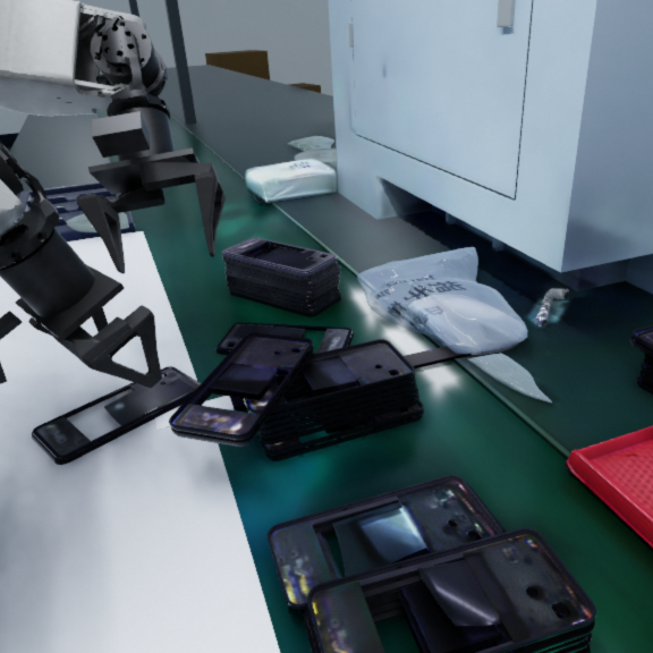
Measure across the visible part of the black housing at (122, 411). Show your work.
Actual span ~ 15.9 cm
Opposite edges: (41, 449), (193, 379)
Apparent span = sqrt((193 - 41)**2 + (449 - 379)**2) = 167 px
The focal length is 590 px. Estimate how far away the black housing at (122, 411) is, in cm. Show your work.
Distance from the camera = focal length * actual span / apparent span = 590 * 15.9 / 167 = 56.2 cm
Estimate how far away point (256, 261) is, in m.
0.795
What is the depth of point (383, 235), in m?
1.049
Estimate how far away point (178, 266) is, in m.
0.971
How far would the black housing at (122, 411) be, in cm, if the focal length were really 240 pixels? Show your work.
Distance from the camera = focal length * actual span / apparent span = 240 * 15.9 / 167 = 22.9 cm
